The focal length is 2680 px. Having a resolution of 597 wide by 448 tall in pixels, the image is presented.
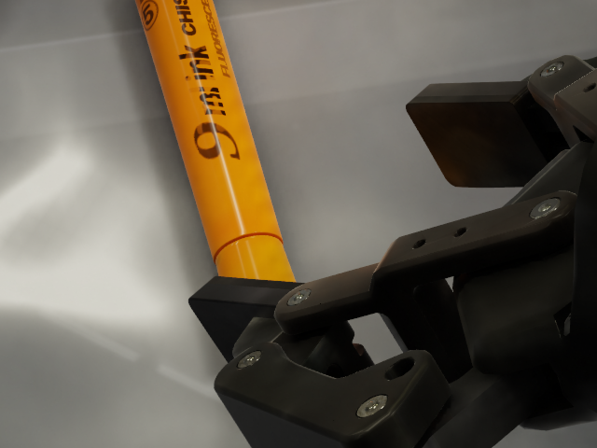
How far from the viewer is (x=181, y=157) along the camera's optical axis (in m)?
0.643

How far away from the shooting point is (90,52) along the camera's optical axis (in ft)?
2.161

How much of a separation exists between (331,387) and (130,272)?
0.176m

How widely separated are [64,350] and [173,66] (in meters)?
0.073

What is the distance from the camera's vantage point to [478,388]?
1.475ft

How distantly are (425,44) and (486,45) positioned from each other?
1.5cm

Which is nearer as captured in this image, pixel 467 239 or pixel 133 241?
pixel 467 239

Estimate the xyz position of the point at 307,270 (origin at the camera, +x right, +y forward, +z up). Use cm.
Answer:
(0.2, 62.7, -1.1)

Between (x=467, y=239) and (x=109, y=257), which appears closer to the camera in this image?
(x=467, y=239)

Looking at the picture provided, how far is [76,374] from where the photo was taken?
614 millimetres

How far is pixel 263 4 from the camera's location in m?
0.665

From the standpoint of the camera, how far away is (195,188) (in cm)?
62.4

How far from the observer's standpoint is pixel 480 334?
0.453 meters

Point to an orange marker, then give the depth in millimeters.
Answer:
[195, 70], 634 millimeters

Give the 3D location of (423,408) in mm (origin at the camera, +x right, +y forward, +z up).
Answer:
(21, 444, -31)

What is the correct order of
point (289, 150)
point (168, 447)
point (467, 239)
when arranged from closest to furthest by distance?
point (467, 239) < point (168, 447) < point (289, 150)

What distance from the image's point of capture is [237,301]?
20.50 inches

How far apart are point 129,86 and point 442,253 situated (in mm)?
197
